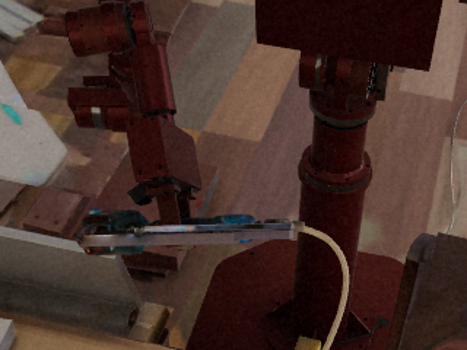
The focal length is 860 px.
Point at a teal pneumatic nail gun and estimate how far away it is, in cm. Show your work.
Pixel: (98, 238)
Edges: (74, 234), (304, 225)
Size in the image = sqrt((304 - 74)^2 + (234 - 225)^2) = 230 px
Physical size: about 27.3 cm
Depth = focal length * physical size / size in the image = 860 * 27.3 / 230 = 102.1 cm
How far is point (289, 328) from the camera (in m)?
1.975
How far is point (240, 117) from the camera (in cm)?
295.2
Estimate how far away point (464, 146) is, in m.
2.955
